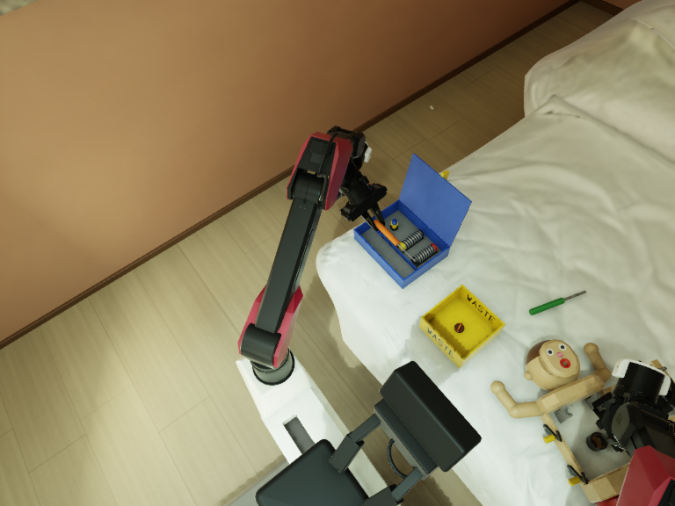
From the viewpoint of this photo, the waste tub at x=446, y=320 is 1.10 m away.
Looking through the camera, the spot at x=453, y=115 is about 2.28 m away.
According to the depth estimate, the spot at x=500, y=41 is 2.49 m from the camera.
